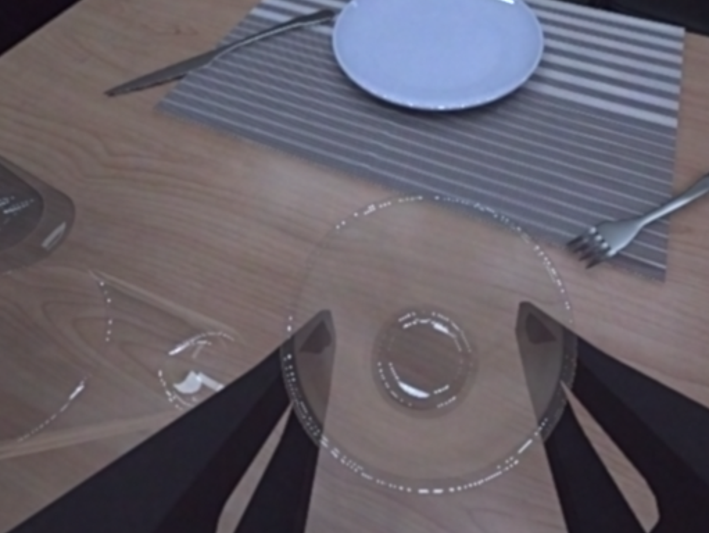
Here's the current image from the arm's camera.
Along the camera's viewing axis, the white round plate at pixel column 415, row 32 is 30.7 cm out.
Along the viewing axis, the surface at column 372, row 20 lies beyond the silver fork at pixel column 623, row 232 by 11.8 cm.
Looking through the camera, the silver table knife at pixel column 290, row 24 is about 34.2 cm away.
